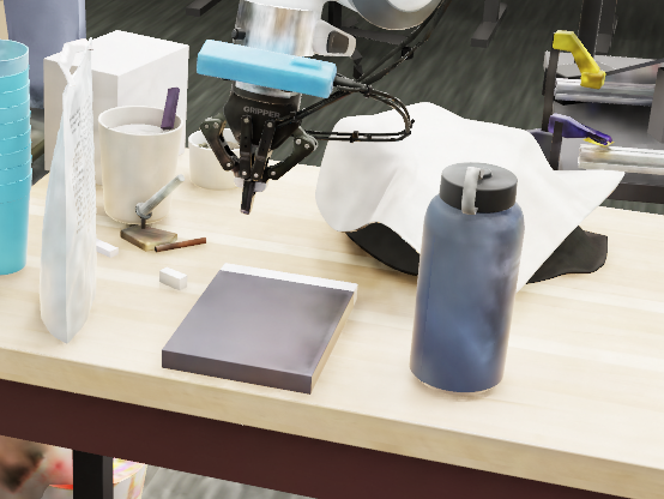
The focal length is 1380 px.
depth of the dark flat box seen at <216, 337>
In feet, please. About 4.4 feet.
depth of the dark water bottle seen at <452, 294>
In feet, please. About 4.2 feet.
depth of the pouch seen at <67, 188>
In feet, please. About 4.2 feet.
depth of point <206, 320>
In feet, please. About 4.5 feet.
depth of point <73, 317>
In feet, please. About 4.5 feet.
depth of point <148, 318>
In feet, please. About 4.7 feet.
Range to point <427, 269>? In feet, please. About 4.2 feet.
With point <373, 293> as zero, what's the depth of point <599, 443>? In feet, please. About -0.8 feet.
